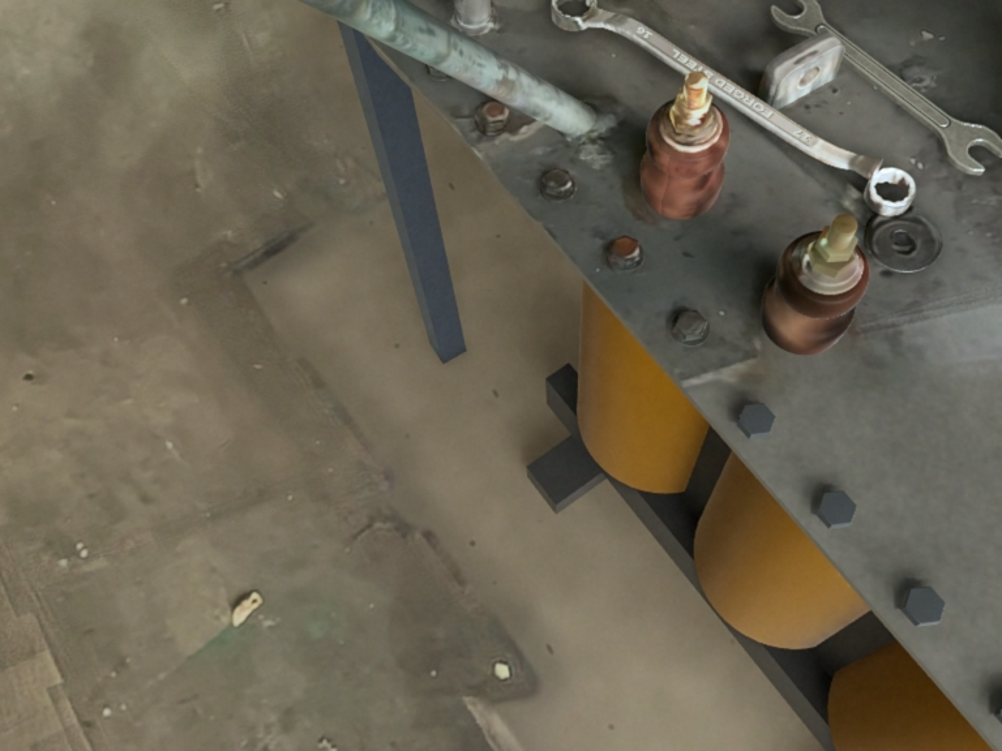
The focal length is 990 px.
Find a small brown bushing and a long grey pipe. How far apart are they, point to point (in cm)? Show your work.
Small brown bushing: pixel (819, 292), depth ≈ 50.9 cm
Long grey pipe: pixel (440, 39), depth ≈ 48.3 cm
Gap across the image ≈ 22.9 cm
Depth gap = 50.9 − 48.3 = 2.6 cm
Total distance = √(gap across the image² + depth gap²) = √(22.9² + 2.6²) = 23.0 cm
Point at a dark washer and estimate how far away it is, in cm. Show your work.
Position in the image: (878, 235)
Edges: (863, 242), (939, 242)
Size in the image = 939 − 863 = 76 px
True size ≈ 4.4 cm
Depth = focal length × true size / size in the image = 990 × 4.4 / 76 = 57.3 cm
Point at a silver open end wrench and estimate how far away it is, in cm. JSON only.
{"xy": [960, 134], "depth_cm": 61.4}
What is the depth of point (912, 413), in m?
0.547
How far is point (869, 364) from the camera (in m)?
0.561
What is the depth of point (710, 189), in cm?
58.6
